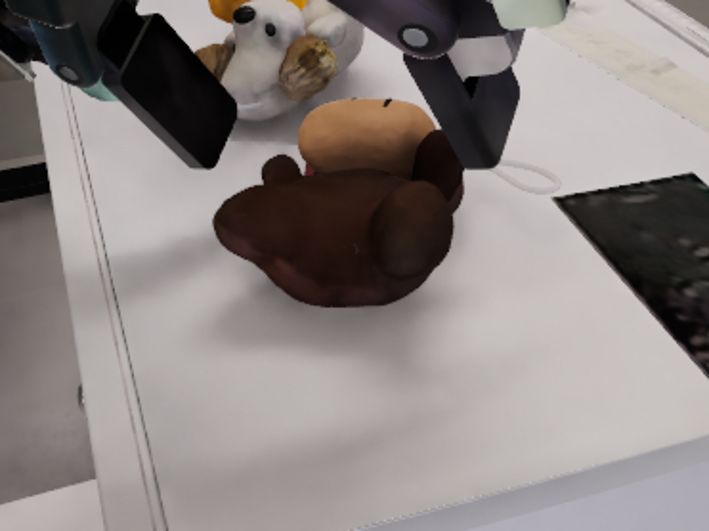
- Estimate the distance from the camera to the surface at (127,522).
A: 157 millimetres B: 259 millimetres
- A
- What's the range from the camera to the surface at (279,467)?
A: 45 millimetres B: 88 millimetres C: 24 millimetres D: 169 millimetres
- D
- whether the surface at (329,505) is farther from the viewer than the surface at (140,323)
A: No B: Yes
- A
- does the surface at (85,411) sit further than 340 millimetres away from the lens
A: No B: Yes
- A
- Let me check the distance from the surface at (85,411) to the surface at (279,467).
A: 238 millimetres B: 108 millimetres C: 49 millimetres
- C
- At what distance from the camera does the surface at (146,310) appear?
A: 331 millimetres B: 543 millimetres C: 202 millimetres D: 124 millimetres
- C
- Compute the depth of the surface at (157,149) in camera coordinates.
A: 258 millimetres B: 364 millimetres
- A
